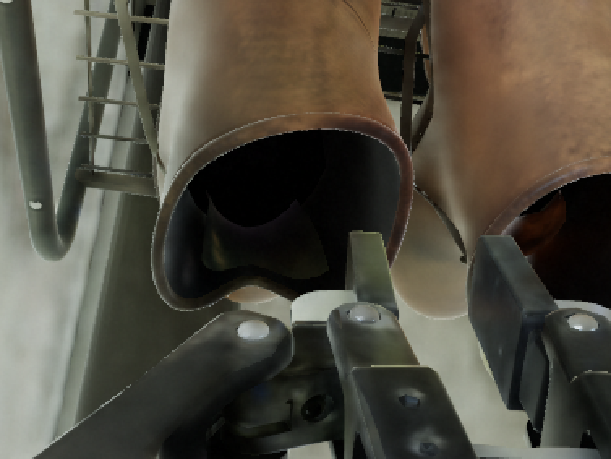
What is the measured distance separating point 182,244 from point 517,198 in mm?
117

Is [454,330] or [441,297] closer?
[441,297]

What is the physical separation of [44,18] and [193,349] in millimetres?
343

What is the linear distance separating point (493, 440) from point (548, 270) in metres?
0.42

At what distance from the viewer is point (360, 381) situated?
10.3 cm

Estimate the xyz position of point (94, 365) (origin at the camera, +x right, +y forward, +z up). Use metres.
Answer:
(-0.161, 0.563, -0.104)

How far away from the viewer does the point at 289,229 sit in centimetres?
31.6

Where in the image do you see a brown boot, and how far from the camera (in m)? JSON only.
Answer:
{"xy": [273, 197], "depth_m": 0.444}

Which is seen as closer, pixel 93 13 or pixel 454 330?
pixel 93 13

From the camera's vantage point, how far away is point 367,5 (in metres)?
0.25

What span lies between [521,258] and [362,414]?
7.5cm

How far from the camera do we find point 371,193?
10.56 inches

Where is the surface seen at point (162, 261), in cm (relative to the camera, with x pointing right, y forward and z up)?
(-4.5, 23.2, -1.0)

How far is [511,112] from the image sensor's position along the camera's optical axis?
0.24 m

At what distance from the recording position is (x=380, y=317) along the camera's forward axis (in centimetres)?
12.8

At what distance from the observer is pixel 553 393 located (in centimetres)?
12.1

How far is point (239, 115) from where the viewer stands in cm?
19.7

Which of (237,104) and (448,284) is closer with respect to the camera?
(237,104)
